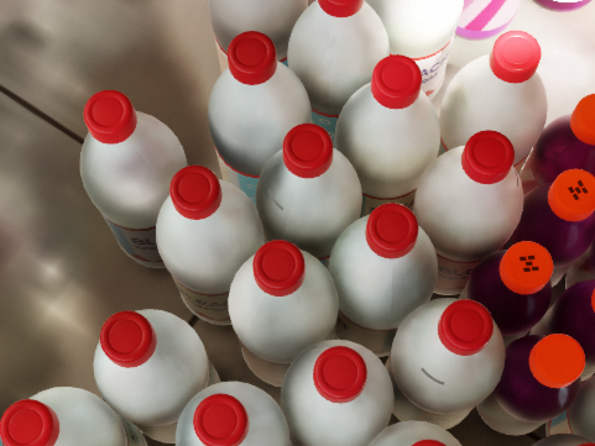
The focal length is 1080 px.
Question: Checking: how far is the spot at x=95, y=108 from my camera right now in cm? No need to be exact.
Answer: 62

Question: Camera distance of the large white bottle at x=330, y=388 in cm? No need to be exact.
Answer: 57

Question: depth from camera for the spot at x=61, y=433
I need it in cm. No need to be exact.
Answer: 59

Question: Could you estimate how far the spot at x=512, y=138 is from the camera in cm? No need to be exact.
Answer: 69

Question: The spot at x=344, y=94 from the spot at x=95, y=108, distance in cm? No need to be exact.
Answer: 18

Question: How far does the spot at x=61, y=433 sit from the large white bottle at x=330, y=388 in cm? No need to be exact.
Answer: 15

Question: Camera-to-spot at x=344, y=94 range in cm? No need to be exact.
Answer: 71

